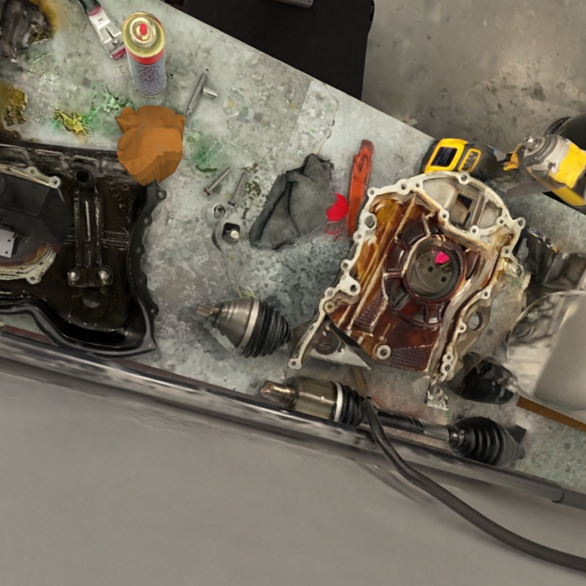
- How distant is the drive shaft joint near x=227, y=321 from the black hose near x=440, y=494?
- 40.1 cm
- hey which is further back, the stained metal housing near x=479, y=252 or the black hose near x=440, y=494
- the stained metal housing
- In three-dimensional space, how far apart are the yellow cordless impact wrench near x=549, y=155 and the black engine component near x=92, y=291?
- 72.4 cm
